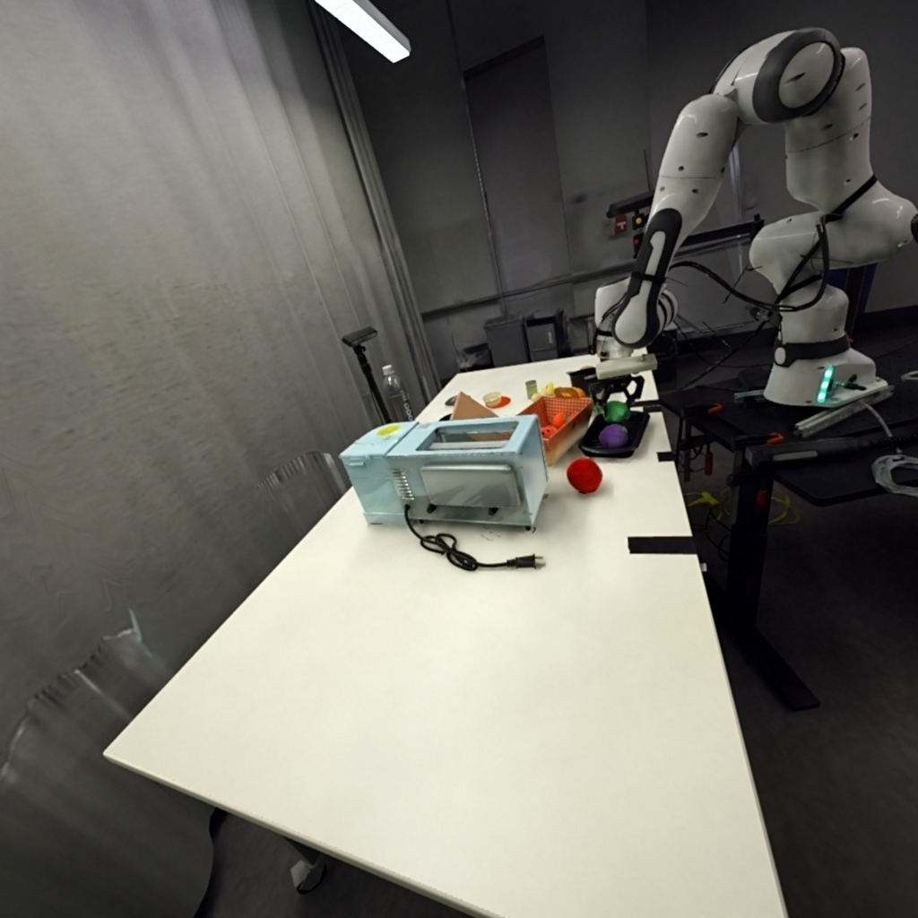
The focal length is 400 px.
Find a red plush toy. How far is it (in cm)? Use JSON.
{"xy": [588, 480], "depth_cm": 89.3}
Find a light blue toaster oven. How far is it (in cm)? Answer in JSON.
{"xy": [495, 471], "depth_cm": 77.2}
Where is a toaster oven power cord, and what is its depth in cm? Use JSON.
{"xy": [468, 567], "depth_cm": 80.0}
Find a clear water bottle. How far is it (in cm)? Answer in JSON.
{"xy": [396, 386], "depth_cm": 128.6}
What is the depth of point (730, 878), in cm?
36.9
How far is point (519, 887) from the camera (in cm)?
39.6
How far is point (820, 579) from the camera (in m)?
1.424
